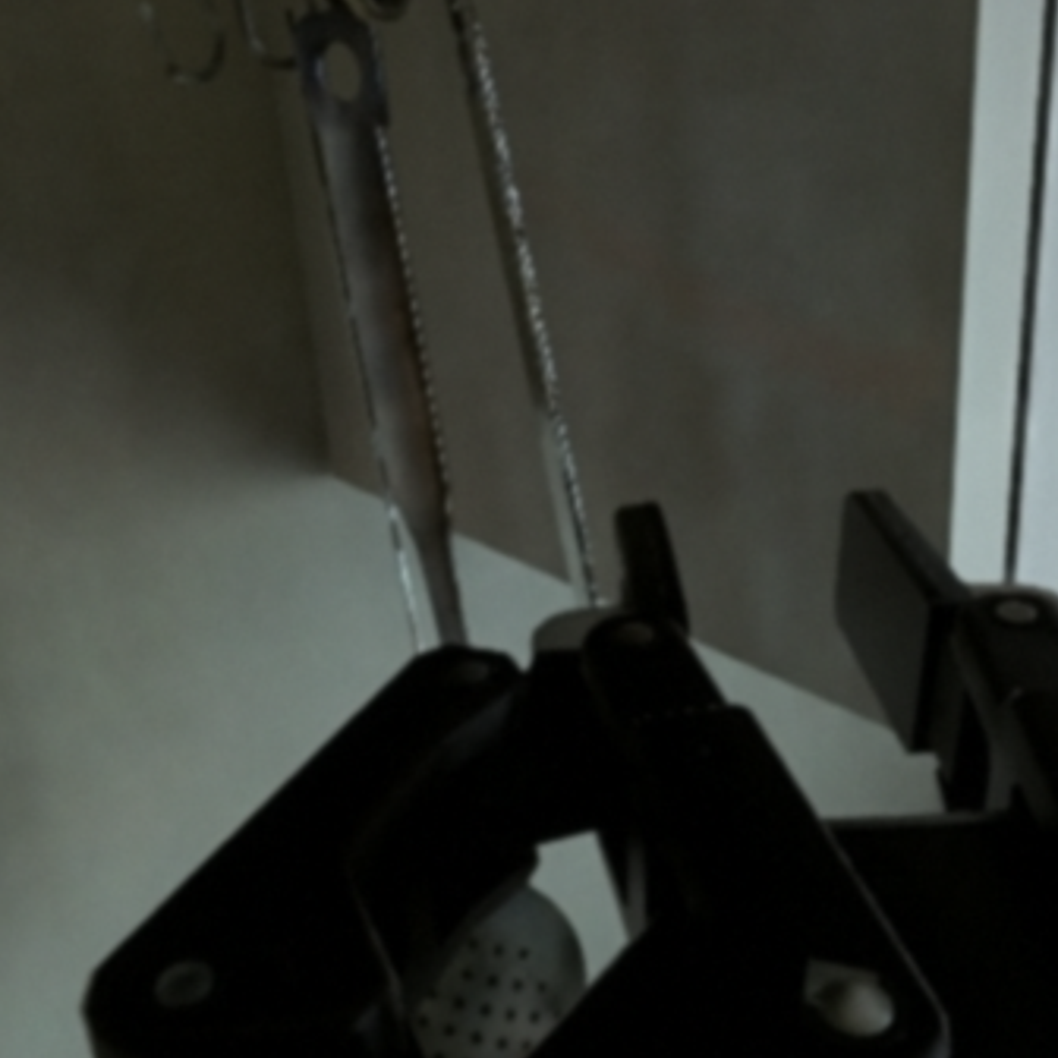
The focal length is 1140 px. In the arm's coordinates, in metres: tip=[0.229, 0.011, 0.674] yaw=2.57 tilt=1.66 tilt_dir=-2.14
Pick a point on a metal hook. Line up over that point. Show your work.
Metal hook: at (395, 4)
Going straight down, the gripper lands: below the image
Error right in the image ≈ -0.050 m
Error up in the image ≈ 0.093 m
Image right, in the arm's axes = (cos(yaw), sin(yaw)) = (cos(2.57), sin(2.57)) = (-0.841, 0.541)
Image up, in the arm's axes = (-sin(yaw), cos(yaw)) = (-0.541, -0.841)
Move = error right × image right + error up × image up = -0.050 × (-0.841, 0.541) + 0.093 × (-0.541, -0.841) = (-0.008, -0.105) m
Goal = tip + move = (0.229, 0.011) + (-0.008, -0.105) = (0.221, -0.094) m
Distance to move = √((-0.008)² + (-0.105)²) = 0.105 m
Lined up already (within 0.02 m)? 0.105 ≥ 0.02, so no
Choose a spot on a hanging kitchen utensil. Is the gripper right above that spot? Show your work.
Hanging kitchen utensil: at (388, 332)
Going straight down, the gripper lands: below the image
Error right in the image ≈ -0.061 m
Error up in the image ≈ 0.107 m
Image right, in the arm's axes = (cos(yaw), sin(yaw)) = (cos(2.57), sin(2.57)) = (-0.841, 0.541)
Image up, in the arm's axes = (-sin(yaw), cos(yaw)) = (-0.541, -0.841)
Move = error right × image right + error up × image up = -0.061 × (-0.841, 0.541) + 0.107 × (-0.541, -0.841) = (-0.007, -0.123) m
Goal = tip + move = (0.229, 0.011) + (-0.007, -0.123) = (0.222, -0.112) m
Distance to move = √((-0.007)² + (-0.123)²) = 0.123 m
Lined up (within 0.02 m)? 0.123 ≥ 0.02, so no
